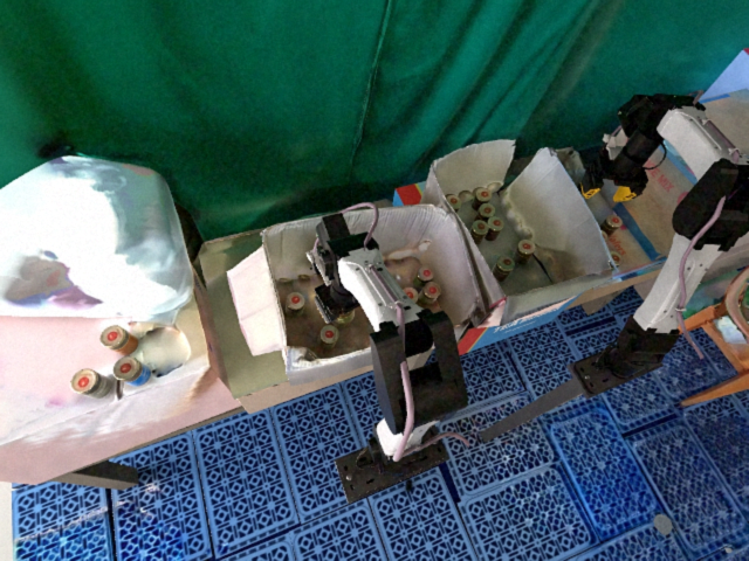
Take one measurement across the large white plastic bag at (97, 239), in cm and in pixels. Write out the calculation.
True size ≈ 33.5 cm
Endpoints: (97, 159), (97, 317)
Size in the image = 317 - 159 = 158 px
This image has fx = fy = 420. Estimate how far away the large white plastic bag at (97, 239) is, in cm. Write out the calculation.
Distance from the camera = focal length · true size / size in the image = 420 · 33.5 / 158 = 89.1 cm
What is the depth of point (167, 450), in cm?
164.3
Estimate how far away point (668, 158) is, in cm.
119.1
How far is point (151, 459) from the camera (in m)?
1.62
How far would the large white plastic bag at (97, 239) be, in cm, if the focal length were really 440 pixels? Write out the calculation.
Distance from the camera = focal length · true size / size in the image = 440 · 33.5 / 158 = 93.3 cm
